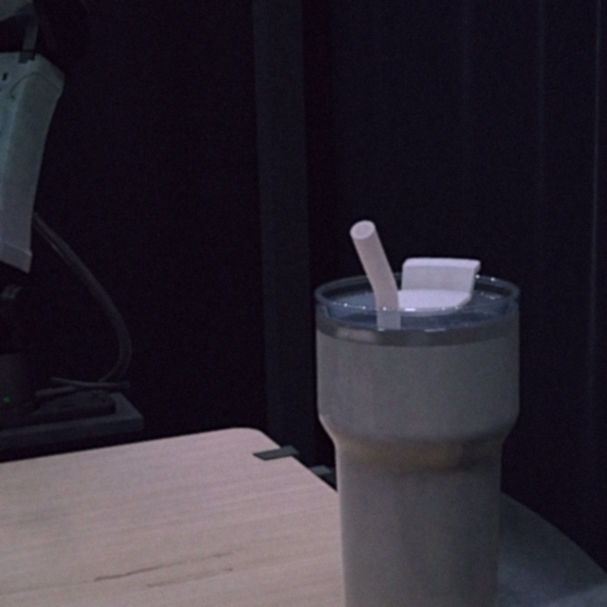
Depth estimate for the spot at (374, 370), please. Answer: approx. 1.7 feet
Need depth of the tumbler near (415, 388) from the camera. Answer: approx. 1.6 feet
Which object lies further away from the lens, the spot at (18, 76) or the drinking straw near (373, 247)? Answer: the spot at (18, 76)
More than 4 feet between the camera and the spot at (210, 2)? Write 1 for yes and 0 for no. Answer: 1
